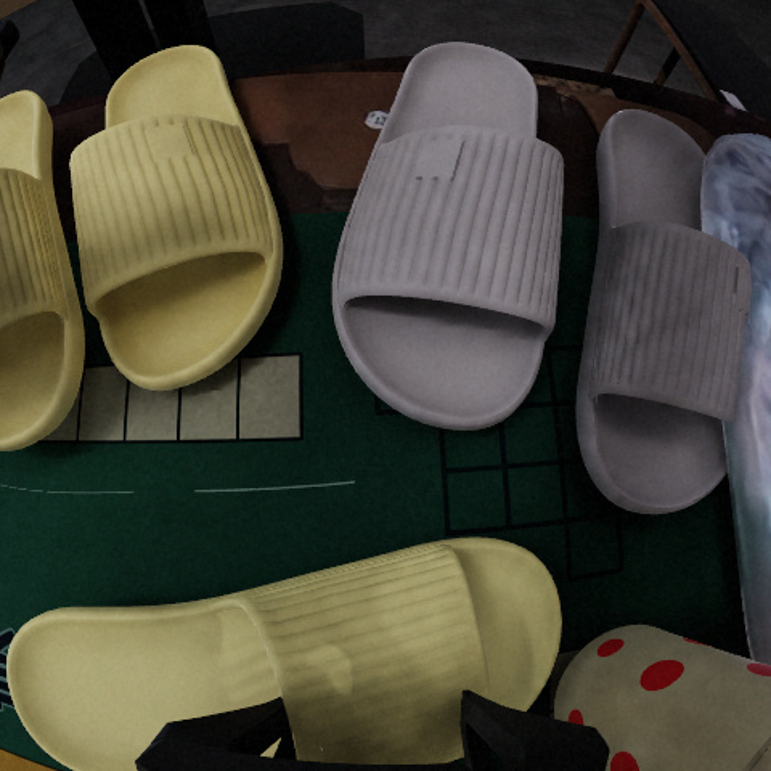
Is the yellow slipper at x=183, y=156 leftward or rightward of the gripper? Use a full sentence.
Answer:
In the photo, the yellow slipper at x=183, y=156 is found to the left of the gripper.
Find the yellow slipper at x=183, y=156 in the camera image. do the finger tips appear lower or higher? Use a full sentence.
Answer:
The finger tips are lower in the camera image.
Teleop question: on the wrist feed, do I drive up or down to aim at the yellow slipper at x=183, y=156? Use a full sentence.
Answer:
Per the wrist feed, pointing the jaws at the yellow slipper at x=183, y=156 needs a move up.
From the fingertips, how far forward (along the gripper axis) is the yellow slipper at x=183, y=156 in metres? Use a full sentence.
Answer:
Moving straight along its axis, the tool tip reaches the level of the yellow slipper at x=183, y=156 after 0.022 m.
